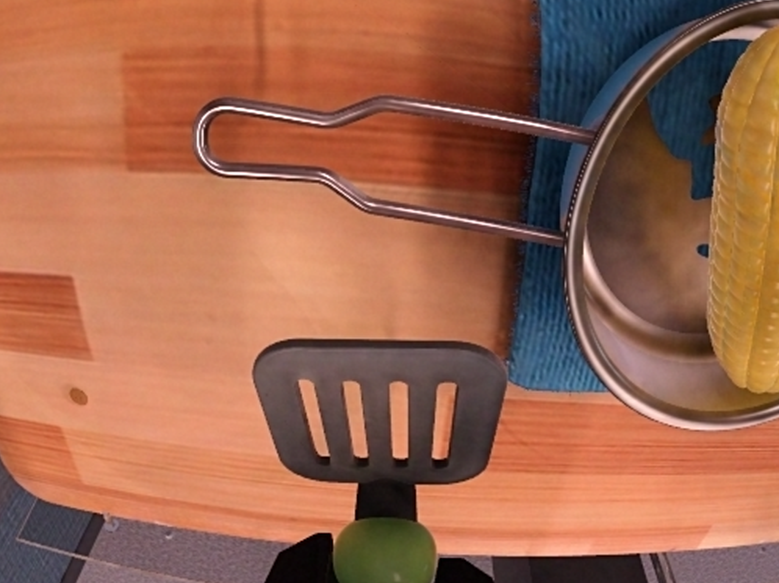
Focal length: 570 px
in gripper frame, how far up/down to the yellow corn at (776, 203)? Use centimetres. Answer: Move 7.3 cm up.
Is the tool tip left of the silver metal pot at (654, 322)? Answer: yep
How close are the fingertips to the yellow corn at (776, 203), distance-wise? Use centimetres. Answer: Close to 10.1 cm.
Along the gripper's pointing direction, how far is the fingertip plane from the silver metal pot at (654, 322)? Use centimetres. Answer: 5.4 cm along the approach axis.
